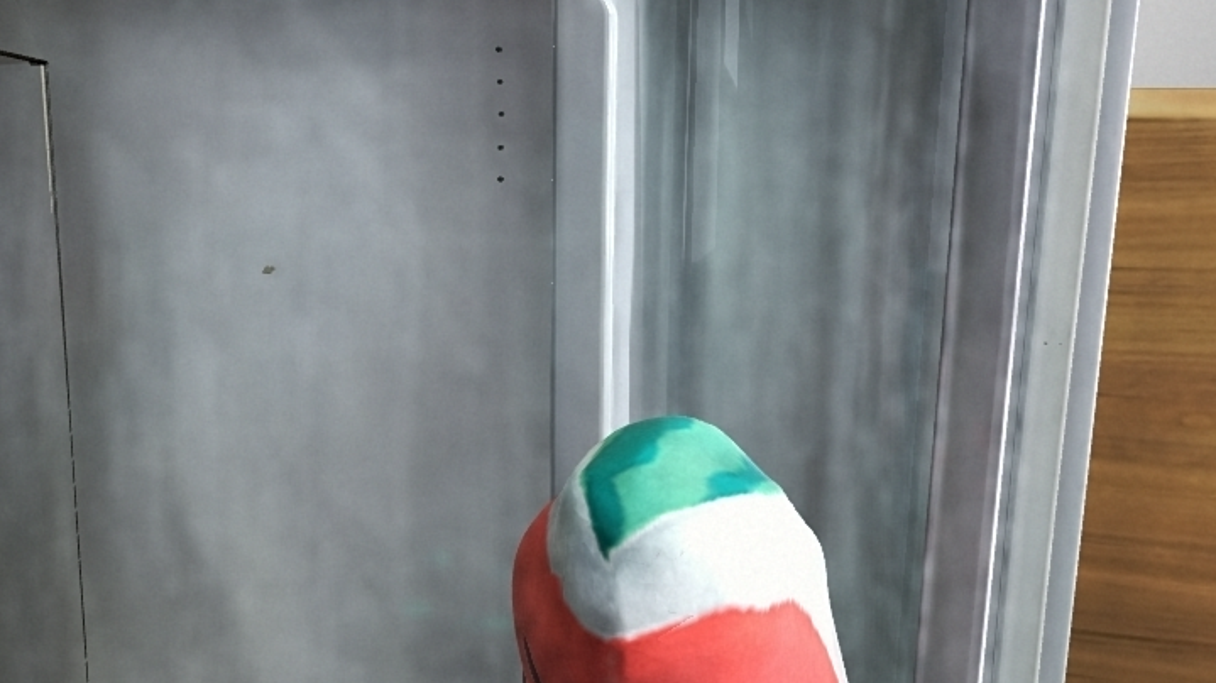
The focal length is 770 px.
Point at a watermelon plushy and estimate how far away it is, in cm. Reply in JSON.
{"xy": [641, 665], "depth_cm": 8.1}
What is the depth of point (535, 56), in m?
0.307
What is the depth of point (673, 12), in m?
0.276
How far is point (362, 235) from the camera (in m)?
0.332
